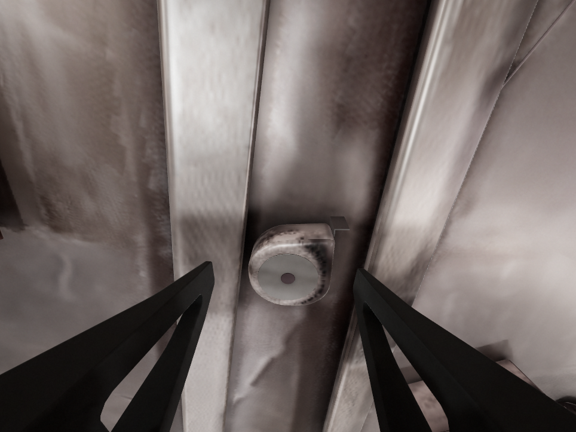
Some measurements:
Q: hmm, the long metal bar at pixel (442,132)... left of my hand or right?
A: right
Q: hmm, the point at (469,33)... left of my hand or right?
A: right
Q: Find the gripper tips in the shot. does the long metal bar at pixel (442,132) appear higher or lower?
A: higher
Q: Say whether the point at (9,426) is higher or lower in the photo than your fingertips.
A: lower
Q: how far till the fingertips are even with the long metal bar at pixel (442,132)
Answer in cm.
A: 1.1 cm
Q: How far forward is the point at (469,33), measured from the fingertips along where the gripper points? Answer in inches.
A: 0.5 in
